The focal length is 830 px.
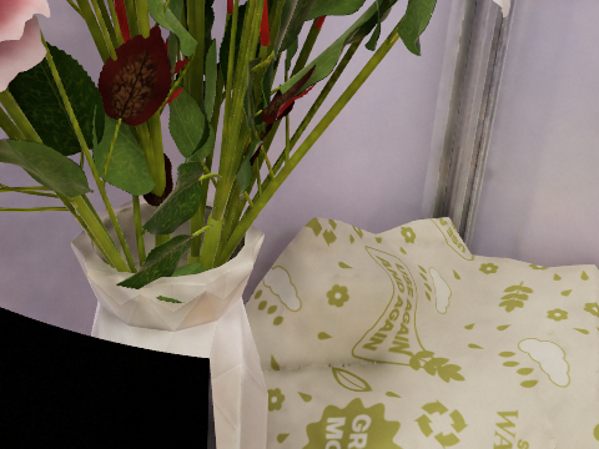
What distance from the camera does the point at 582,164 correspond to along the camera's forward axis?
23.41 inches

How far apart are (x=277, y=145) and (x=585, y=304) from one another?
0.775 feet

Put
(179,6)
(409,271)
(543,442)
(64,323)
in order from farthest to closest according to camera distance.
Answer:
(409,271)
(543,442)
(64,323)
(179,6)

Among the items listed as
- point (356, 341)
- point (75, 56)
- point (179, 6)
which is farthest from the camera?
point (356, 341)

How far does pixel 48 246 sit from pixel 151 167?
0.144 m

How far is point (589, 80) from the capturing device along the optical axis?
571 mm

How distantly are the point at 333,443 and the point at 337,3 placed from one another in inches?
11.01

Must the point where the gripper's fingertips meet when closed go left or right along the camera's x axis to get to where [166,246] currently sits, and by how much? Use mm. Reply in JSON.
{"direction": "left", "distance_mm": 51}

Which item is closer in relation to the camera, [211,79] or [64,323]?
[211,79]

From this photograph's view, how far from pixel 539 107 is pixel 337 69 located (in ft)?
1.163

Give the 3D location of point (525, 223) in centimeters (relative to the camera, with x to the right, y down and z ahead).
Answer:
(17.5, 0.0, 64.4)

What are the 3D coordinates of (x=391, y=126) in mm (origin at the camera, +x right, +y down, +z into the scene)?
(65, -70, 594)

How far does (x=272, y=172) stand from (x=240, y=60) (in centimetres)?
4.5

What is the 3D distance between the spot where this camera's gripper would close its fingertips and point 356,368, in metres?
0.411

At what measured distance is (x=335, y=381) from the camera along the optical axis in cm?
51.0

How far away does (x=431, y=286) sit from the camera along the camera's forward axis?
568mm

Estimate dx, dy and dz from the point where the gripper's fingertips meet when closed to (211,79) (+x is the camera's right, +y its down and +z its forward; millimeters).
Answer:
(-37, -66, 174)

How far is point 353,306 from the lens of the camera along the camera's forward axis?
50.4 cm

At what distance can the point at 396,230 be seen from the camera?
1.944 ft

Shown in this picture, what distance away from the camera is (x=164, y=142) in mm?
442

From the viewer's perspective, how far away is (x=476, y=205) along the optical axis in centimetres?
66.4

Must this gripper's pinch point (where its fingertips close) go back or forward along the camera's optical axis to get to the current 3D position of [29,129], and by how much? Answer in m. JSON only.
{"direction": "forward", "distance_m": 0.115}

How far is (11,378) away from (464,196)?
2.161 feet

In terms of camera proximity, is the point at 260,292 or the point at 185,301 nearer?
the point at 185,301

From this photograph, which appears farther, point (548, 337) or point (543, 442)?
point (548, 337)

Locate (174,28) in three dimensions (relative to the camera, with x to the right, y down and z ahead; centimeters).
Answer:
(-4.1, -6.4, 27.0)

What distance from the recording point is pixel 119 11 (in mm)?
272
